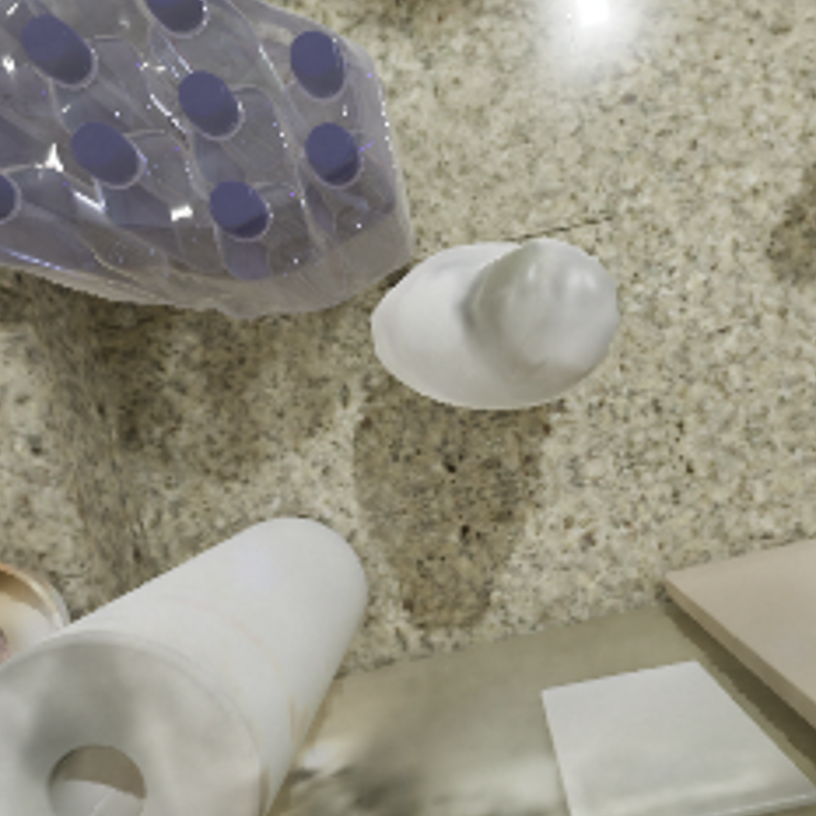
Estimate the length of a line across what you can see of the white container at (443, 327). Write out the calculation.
Actual size ≈ 10.4 cm
Opposite edges: (489, 242), (501, 409)
Size in pixels = √((501 - 489)² + (409 - 242)²) = 167 px
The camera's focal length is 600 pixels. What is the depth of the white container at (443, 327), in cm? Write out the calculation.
Depth = focal length × actual size / size in pixels = 600 × 10.4 / 167 = 37.4 cm
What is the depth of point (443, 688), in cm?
47.5
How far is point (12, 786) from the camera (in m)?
0.251
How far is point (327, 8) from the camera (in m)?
0.521
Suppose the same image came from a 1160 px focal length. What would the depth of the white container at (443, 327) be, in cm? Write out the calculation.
Depth = focal length × actual size / size in pixels = 1160 × 10.4 / 167 = 72.2 cm
